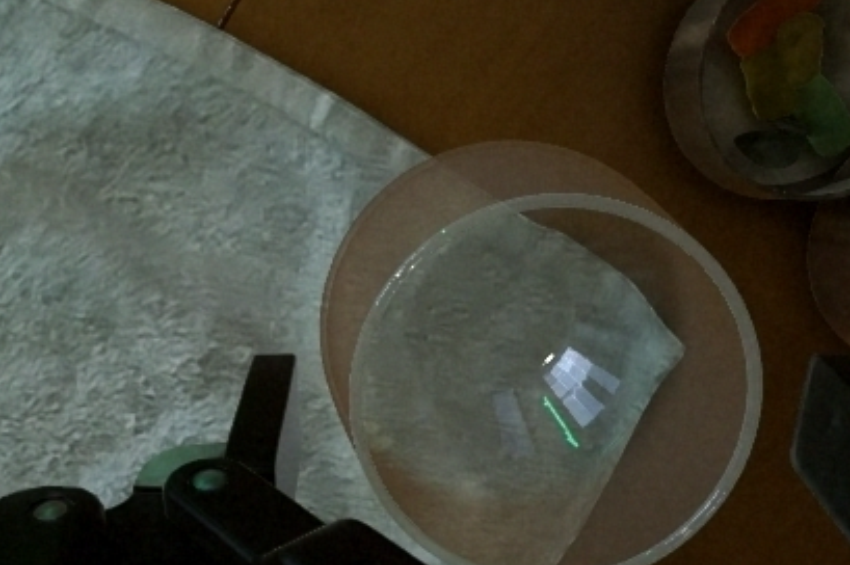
> Does the stemless wine glass near (533, 395) have a width larger than 5 centimeters? Reply YES or NO.
YES
> Camera distance of the green jelly sweet near (834, 127)?
about 24.1 centimeters
> I want to know how far the yellow jelly sweet near (805, 28) is from the camera.
about 22.9 centimeters
> Estimate the real-world distance between the orange jelly sweet near (749, 23) and the green jelly sweet near (834, 127).
about 3.6 centimeters
